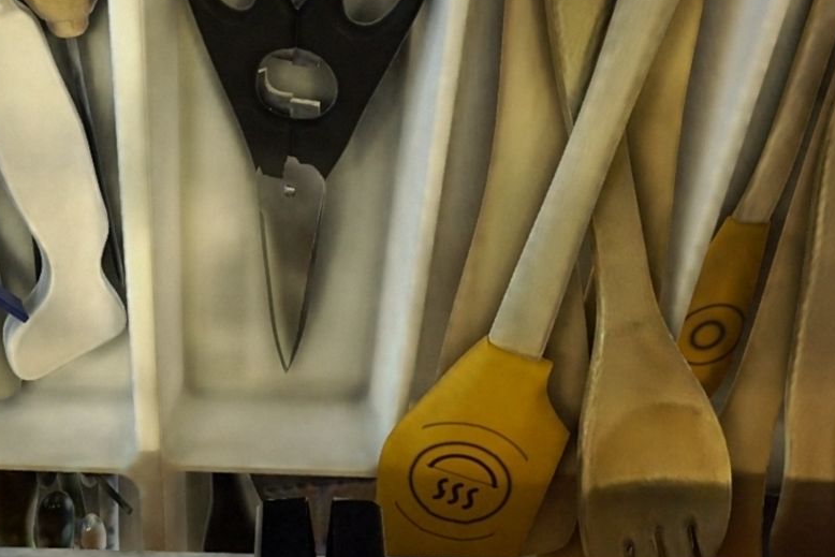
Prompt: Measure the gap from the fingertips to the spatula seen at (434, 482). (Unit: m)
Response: 0.213 m

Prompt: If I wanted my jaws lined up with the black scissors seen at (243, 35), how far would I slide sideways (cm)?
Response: left by 2.0 cm

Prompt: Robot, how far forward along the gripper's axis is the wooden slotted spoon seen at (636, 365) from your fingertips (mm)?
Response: 156 mm

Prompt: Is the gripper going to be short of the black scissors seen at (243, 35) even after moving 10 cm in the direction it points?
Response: yes

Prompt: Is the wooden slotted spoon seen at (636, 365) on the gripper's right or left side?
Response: right

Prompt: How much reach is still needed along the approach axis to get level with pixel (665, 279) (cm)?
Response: 17.6 cm

